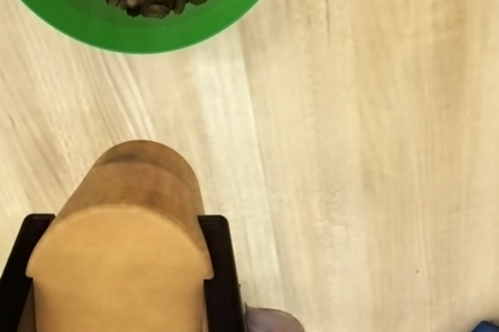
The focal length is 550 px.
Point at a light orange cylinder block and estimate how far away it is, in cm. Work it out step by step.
Position in the image: (103, 259)
Edge pixels: (26, 275), (207, 248)
Span in pixels = sqrt((207 - 26)^2 + (275 - 248)^2) = 183 px
Real span: about 3.6 cm
Distance from the camera = focal length * real span / span in pixels = 550 * 3.6 / 183 = 10.8 cm
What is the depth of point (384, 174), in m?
0.30
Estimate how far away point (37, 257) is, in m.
0.11
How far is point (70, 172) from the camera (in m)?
0.30
